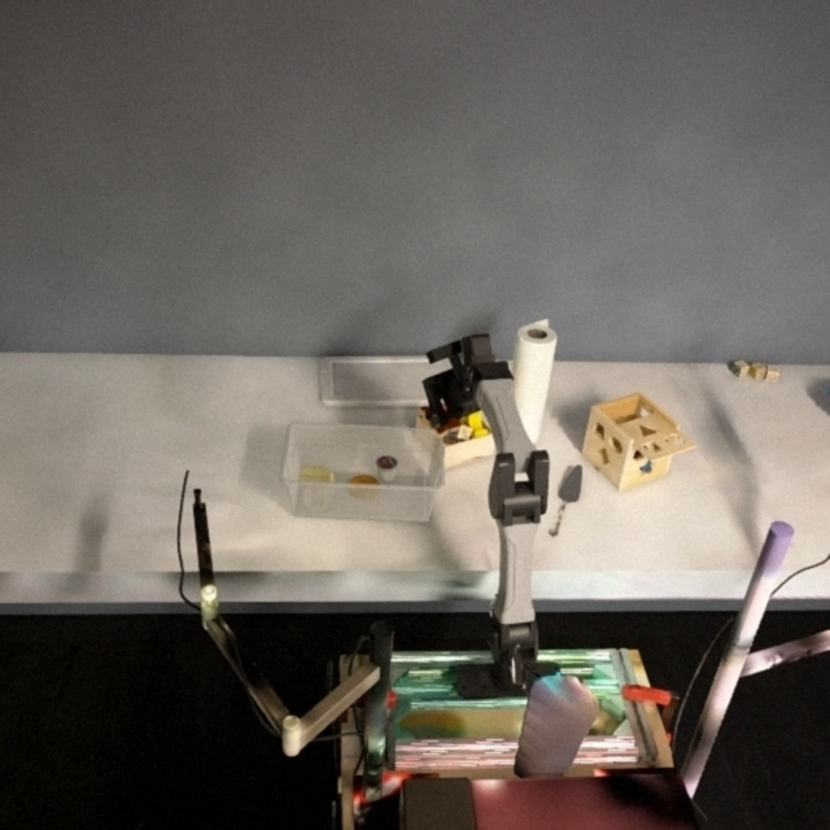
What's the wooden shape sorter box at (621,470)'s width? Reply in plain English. About 0.23 m across.
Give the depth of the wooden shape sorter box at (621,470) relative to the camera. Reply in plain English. Maybe 2.21 m.
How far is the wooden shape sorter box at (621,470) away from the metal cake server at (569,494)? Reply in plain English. Close to 0.13 m.
